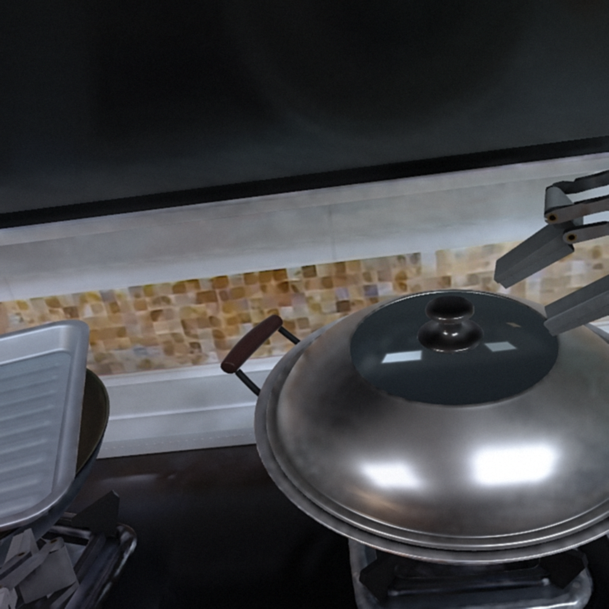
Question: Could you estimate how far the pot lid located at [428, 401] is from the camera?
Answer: About 53.1 centimetres

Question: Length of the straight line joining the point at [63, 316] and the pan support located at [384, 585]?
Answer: About 56.5 centimetres

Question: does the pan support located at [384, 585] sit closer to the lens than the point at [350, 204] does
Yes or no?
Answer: Yes

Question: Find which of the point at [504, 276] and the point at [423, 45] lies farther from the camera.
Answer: The point at [423, 45]

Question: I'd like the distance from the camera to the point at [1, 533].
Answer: About 69.3 centimetres

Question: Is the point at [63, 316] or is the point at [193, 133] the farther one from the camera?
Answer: The point at [63, 316]

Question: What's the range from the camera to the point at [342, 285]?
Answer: About 87.8 centimetres

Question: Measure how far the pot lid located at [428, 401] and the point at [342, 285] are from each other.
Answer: About 36.6 centimetres

